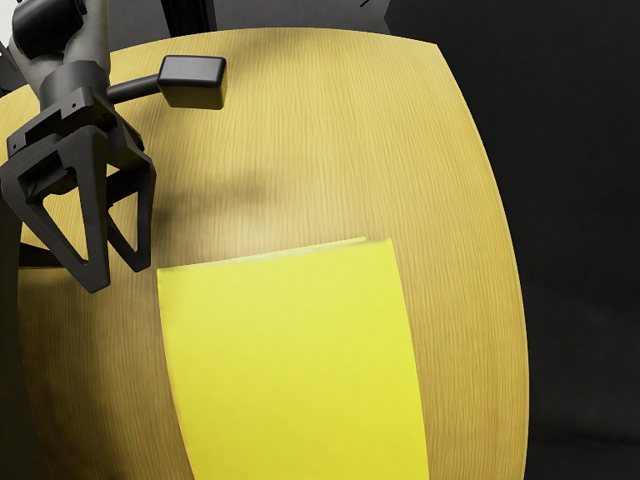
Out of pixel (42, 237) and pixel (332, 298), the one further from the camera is pixel (332, 298).
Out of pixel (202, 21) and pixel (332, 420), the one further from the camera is pixel (202, 21).
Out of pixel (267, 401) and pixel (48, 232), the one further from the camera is pixel (267, 401).
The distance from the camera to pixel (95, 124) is 13 cm.
